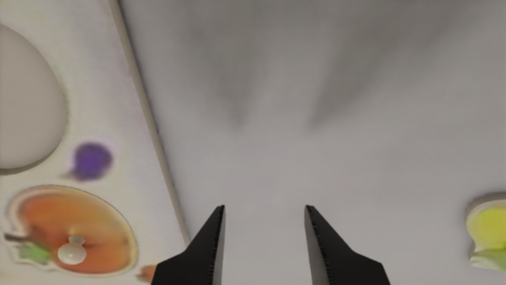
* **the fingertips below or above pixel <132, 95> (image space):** below
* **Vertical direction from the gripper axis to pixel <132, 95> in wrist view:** up
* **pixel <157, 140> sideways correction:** left by 3.9 cm
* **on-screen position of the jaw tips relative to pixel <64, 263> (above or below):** above
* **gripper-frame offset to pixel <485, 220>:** right by 10.3 cm, down by 3.8 cm, forward by 4.6 cm
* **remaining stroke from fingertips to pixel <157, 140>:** 3.0 cm
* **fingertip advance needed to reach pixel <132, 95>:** 1.8 cm
